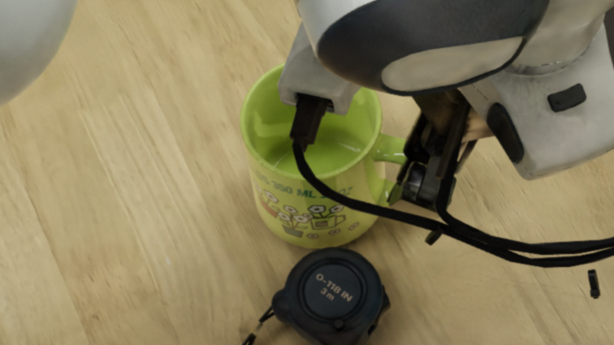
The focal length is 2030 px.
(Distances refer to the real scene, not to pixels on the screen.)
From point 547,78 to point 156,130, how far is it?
37.4cm

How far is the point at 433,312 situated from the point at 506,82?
0.880 feet

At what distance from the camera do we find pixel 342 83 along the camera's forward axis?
104.3cm

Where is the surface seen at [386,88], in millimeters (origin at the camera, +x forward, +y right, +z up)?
(957, 38, 39)

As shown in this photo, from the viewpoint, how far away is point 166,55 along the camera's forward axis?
136.2 centimetres

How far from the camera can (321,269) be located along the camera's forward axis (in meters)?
1.240

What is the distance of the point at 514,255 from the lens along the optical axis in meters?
1.064

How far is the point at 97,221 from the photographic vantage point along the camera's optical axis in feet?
4.284

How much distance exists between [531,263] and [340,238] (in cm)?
23.1

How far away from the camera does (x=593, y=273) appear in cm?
105.7

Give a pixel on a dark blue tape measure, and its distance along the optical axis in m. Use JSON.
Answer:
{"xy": [343, 288], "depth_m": 1.234}

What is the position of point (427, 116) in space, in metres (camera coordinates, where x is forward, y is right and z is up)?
(1.113, 0.066, 0.031)

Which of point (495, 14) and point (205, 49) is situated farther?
point (205, 49)

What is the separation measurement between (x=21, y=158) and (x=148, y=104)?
0.297 feet

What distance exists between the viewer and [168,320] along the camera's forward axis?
1269mm

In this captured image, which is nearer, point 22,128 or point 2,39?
point 2,39

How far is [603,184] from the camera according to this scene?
4.245ft

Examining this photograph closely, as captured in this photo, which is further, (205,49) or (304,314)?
(205,49)
